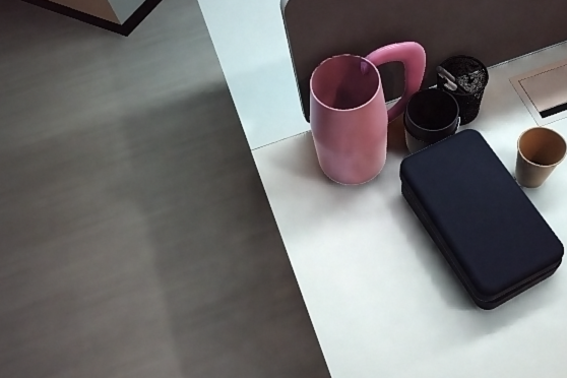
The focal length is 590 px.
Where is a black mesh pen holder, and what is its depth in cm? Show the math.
Pixel: (465, 114)
Edges: (449, 58), (479, 107)
Span in pixels = sqrt((479 - 449)**2 + (107 - 58)**2) = 57 px
Physical span ~ 10.3 cm
Depth = focal length * physical span / span in pixels = 590 * 10.3 / 57 = 106.6 cm
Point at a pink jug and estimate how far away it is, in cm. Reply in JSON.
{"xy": [363, 131], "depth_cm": 89.2}
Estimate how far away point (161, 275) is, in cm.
177.7
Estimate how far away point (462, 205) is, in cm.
91.0
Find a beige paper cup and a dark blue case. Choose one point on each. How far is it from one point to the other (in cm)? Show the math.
Beige paper cup: at (540, 163), depth ~ 102.7 cm
Dark blue case: at (498, 223), depth ~ 89.4 cm
Difference in the image plane ~ 14.4 cm
Depth difference = 102.7 - 89.4 = 13.3 cm
Total distance = sqrt(difference in the image plane**2 + depth difference**2) = sqrt(14.4**2 + 13.3**2) = 19.6 cm
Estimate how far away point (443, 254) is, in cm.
95.8
